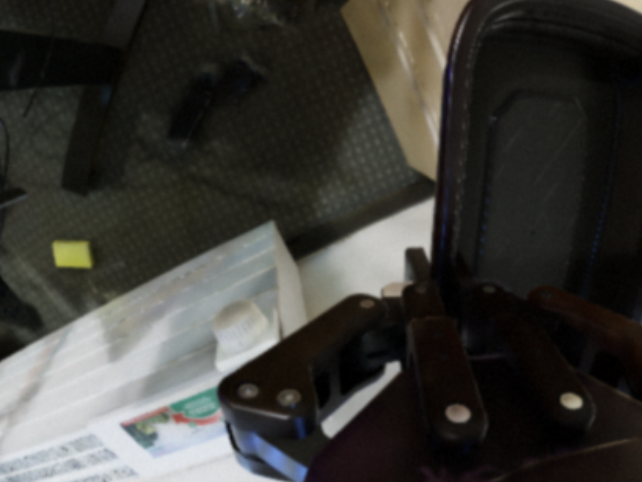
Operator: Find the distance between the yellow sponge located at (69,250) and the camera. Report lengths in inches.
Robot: 37.7 in
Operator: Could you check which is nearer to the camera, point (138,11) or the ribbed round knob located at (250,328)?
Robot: the ribbed round knob located at (250,328)
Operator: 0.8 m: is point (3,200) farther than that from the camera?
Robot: no
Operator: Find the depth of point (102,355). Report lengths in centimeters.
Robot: 62.5 cm
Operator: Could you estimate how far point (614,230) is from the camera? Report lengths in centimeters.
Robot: 19.2 cm
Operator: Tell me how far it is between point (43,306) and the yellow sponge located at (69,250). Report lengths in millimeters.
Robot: 247 mm
